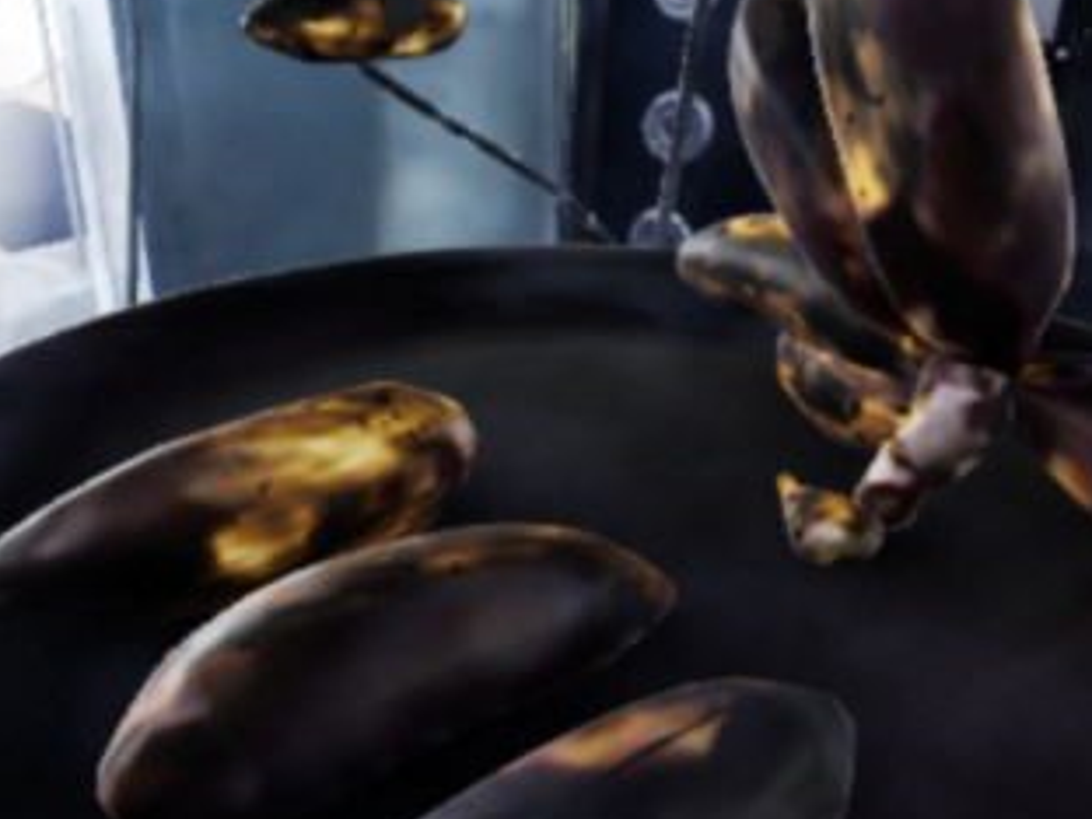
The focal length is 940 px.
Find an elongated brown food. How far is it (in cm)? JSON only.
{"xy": [236, 761], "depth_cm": 10.5}
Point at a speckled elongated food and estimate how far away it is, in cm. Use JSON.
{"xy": [173, 544], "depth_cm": 14.0}
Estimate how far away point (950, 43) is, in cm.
14.3
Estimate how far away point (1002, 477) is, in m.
0.195
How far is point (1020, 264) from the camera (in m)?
0.148
